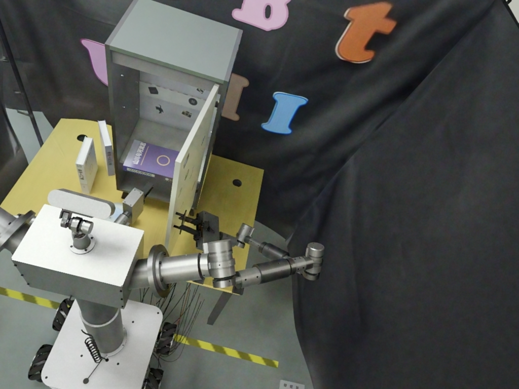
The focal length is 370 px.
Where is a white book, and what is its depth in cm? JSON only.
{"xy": [87, 175], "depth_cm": 180.3}
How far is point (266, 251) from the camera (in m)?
1.44
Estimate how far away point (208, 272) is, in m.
1.11
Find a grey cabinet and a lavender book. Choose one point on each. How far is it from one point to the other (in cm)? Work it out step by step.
Grey cabinet: pixel (167, 45), depth ≈ 123.4 cm
Lavender book: pixel (103, 132), depth ≈ 183.2 cm
Difference in the image plane ≈ 50.2 cm
Depth difference = 183.2 - 123.4 = 59.8 cm
Distance = √(difference in the image plane² + depth difference²) = √(50.2² + 59.8²) = 78.1 cm
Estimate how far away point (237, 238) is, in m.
1.54
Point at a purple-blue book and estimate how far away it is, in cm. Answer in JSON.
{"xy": [152, 156], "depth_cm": 167.9}
